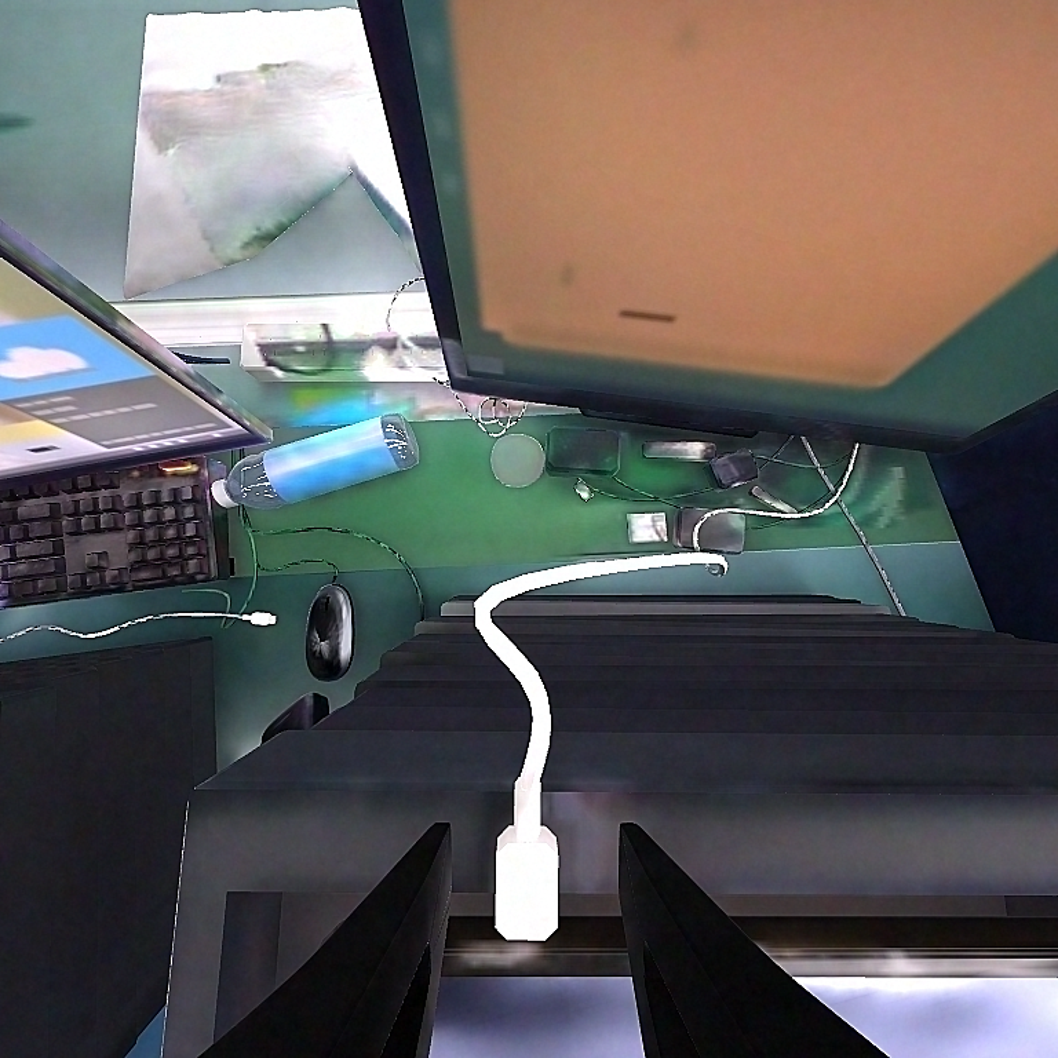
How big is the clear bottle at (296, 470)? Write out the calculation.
Physical size ≈ 20.4 cm
Endpoints: (226, 492), (414, 436)
Apparent size = √((414 - 226)² + (492 - 436)²) = 196 px
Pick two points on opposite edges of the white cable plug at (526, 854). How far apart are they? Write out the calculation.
Physical size ≈ 2.9 cm
Endpoints: (526, 791), (526, 939)
Apparent size = 939 - 791 = 148 px
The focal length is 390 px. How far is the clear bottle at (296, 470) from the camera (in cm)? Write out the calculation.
Depth = focal length · physical size / apparent size = 390 · 20.4 / 196 = 40.6 cm
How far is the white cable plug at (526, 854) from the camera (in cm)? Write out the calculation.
Depth = focal length · physical size / apparent size = 390 · 2.9 / 148 = 7.6 cm
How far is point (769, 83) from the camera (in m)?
0.163
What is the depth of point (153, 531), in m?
0.398
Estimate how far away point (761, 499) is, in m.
0.454
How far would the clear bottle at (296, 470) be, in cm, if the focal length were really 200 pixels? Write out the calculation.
Depth = focal length · physical size / apparent size = 200 · 20.4 / 196 = 20.8 cm
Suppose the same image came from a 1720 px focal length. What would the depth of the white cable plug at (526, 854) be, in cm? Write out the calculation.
Depth = focal length · physical size / apparent size = 1720 · 2.9 / 148 = 33.7 cm
